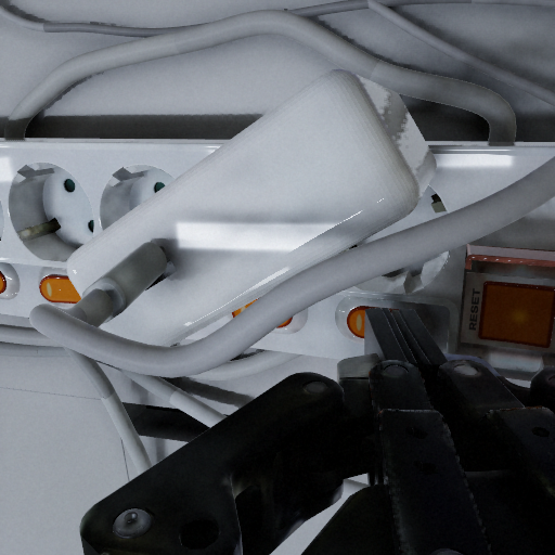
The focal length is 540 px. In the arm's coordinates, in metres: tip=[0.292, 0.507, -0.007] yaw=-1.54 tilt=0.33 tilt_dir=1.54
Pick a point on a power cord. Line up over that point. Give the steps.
Power cord: at (155, 49)
Where the gripper would land: (392, 328)
Offset right in the picture: about -0.100 m
Offset up in the picture: about 0.093 m
Picture right, in the arm's axes = (cos(yaw), sin(yaw)) = (cos(-1.54), sin(-1.54)) = (0.031, -1.000)
Picture up, in the arm's axes = (-sin(yaw), cos(yaw)) = (1.000, 0.031)
Move = offset right * picture right + offset up * picture up = -0.100 * (0.031, -1.000) + 0.093 * (1.000, 0.031) = (0.090, 0.103) m
New position = tip + move = (0.292, 0.507) + (0.090, 0.103) = (0.382, 0.610) m
Distance to move = sqrt(0.090^2 + 0.103^2) = 0.137 m
Lined up already (within 0.02 m)? 0.137 >= 0.02, so no
